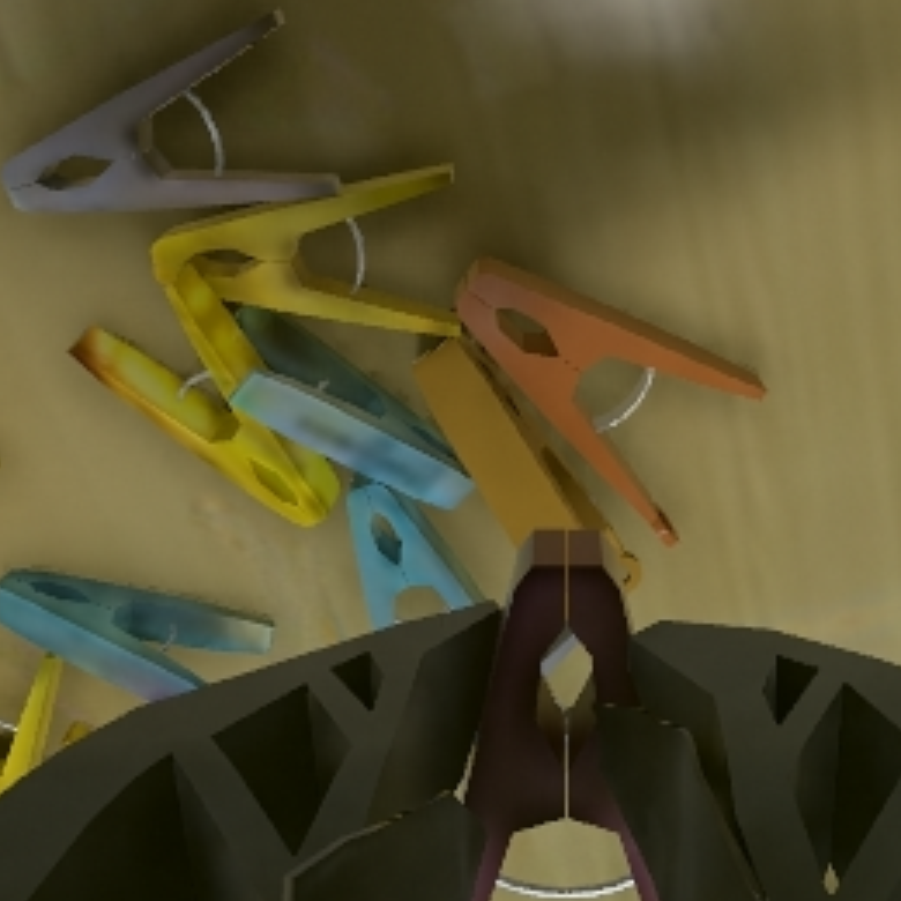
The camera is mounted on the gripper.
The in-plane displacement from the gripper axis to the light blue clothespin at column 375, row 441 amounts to 3.6 centimeters left and 1.0 centimeters down.
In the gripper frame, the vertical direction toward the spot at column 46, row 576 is down.
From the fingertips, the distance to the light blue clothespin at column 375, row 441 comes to 11.5 centimeters.
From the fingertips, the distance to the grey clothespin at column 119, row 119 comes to 14.0 centimeters.
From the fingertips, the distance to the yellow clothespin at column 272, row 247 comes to 12.7 centimeters.
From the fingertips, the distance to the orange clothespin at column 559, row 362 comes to 11.7 centimeters.
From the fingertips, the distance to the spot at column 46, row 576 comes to 17.2 centimeters.
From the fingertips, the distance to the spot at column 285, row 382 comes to 10.9 centimeters.
